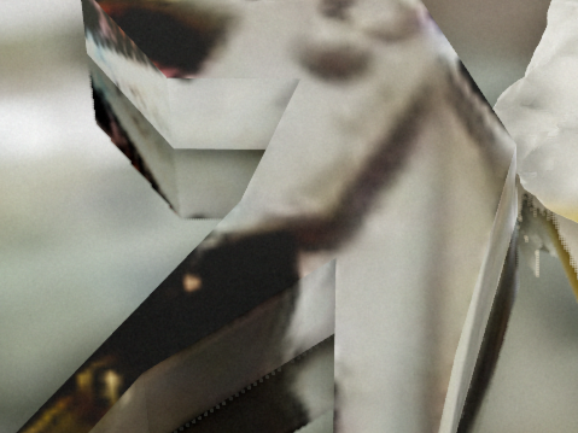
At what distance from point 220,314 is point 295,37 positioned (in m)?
0.078

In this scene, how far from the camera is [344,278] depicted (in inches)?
24.52

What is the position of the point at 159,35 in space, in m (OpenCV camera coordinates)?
(-0.024, -0.034, 0.678)

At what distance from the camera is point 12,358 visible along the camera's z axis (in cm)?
63.7

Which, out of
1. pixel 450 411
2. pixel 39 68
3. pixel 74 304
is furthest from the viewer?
pixel 39 68

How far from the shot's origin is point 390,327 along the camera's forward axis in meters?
0.613

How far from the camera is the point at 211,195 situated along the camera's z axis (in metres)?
0.668

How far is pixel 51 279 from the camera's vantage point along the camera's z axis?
2.143 feet

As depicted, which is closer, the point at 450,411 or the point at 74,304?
the point at 450,411

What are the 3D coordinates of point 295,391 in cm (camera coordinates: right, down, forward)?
(0.1, 3.0, 62.7)

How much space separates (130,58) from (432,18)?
2.26 inches

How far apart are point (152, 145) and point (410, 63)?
0.052 metres

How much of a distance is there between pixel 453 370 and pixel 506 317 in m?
0.036

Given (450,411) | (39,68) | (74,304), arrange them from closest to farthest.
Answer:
(450,411), (74,304), (39,68)

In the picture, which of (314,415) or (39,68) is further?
(39,68)

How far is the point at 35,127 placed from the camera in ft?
2.253

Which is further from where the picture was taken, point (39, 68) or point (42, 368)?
point (39, 68)

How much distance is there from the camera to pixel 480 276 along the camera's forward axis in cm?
62.4

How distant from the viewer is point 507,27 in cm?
70.3

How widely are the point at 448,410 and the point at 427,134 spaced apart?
68mm

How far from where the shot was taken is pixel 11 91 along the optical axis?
69.6 centimetres

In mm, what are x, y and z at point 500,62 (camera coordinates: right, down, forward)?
(41, -30, 694)

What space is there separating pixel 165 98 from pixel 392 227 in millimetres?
62
